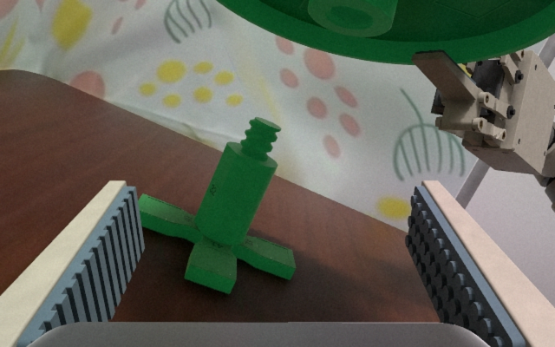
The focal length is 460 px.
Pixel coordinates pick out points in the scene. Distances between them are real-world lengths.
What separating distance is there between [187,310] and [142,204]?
108mm

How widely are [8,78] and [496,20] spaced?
1.674 feet

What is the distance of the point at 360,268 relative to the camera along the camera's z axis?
1.474ft

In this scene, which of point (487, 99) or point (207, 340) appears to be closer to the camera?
point (207, 340)

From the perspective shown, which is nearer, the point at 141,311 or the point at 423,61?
the point at 141,311

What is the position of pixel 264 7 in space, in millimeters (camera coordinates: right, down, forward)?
(-9, -115, 316)

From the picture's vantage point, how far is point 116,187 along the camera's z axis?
11.4cm

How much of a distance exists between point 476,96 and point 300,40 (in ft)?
0.42

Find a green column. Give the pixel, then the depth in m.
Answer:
[238, 171], 0.326 m

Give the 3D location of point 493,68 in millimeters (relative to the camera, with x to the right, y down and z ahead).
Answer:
(163, -79, 344)

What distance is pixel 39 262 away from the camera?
0.281 feet

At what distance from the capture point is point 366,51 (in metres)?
0.33

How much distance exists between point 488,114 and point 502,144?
1.21 inches

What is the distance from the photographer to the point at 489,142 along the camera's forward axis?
0.35 m

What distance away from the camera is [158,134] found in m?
0.57

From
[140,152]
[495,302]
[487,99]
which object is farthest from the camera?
[140,152]

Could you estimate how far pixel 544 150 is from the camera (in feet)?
1.31

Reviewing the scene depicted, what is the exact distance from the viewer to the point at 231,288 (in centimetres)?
30.2
